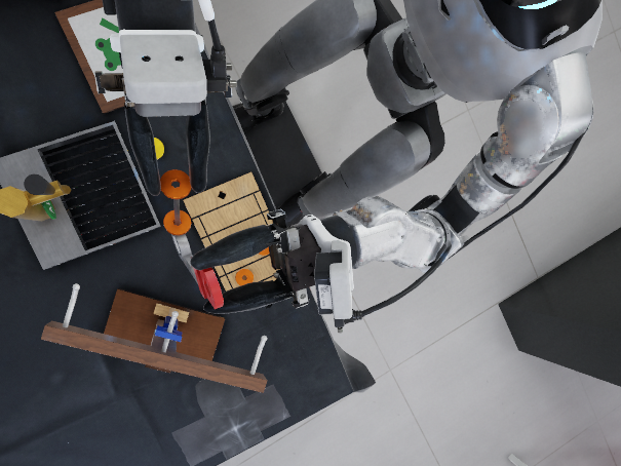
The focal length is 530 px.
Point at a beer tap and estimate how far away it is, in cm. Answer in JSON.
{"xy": [54, 245], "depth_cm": 67.5}
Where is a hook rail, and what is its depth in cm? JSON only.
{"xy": [140, 317], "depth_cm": 72.2}
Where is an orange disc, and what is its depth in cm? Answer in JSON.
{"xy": [171, 193], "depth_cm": 44.3}
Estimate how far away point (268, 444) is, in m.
1.607
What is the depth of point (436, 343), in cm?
171.8
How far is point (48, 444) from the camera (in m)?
0.722
